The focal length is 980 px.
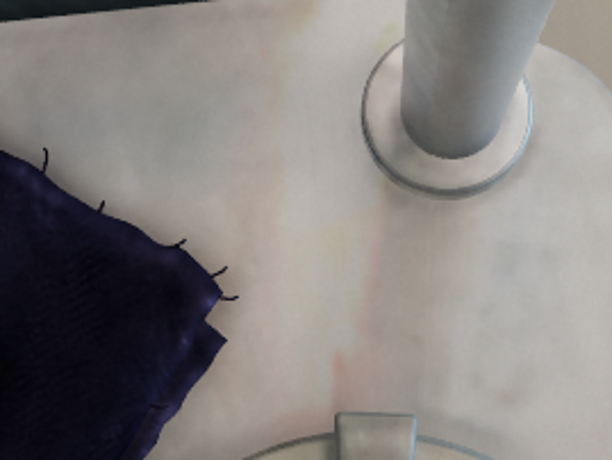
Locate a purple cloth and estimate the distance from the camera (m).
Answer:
(80, 392), 0.224 m

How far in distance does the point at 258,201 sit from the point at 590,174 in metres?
0.08

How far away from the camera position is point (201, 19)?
9.57 inches

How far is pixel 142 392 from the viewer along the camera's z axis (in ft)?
0.73

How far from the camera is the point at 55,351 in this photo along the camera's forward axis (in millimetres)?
227

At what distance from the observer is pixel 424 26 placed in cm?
15.8

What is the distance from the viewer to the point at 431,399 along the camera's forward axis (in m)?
0.22

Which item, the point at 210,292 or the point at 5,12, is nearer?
the point at 210,292

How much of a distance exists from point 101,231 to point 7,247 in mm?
22

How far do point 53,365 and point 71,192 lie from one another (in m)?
0.04

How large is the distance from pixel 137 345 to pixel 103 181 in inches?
1.62

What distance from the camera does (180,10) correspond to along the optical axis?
0.800 ft

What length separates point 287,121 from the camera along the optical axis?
9.33 inches

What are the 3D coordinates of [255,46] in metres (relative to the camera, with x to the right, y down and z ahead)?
(-0.012, -0.044, 0.241)

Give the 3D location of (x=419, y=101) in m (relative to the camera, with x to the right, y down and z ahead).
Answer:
(0.023, -0.026, 0.195)

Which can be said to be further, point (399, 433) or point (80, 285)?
point (80, 285)

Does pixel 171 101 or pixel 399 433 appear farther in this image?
pixel 171 101

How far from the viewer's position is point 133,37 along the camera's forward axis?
0.24m
